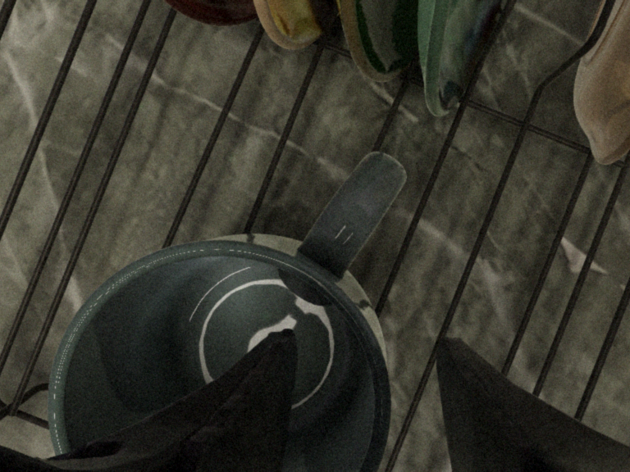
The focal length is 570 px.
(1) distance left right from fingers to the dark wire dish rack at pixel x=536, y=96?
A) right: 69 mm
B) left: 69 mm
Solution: A
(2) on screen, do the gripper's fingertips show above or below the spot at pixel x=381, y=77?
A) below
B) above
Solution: A
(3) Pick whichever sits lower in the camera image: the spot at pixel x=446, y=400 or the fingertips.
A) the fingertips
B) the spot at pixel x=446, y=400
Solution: B
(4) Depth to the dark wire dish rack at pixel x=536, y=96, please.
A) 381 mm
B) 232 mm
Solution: B
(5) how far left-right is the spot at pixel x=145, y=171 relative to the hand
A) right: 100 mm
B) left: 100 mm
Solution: B
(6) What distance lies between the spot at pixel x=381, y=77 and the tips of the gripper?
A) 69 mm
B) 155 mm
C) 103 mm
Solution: C
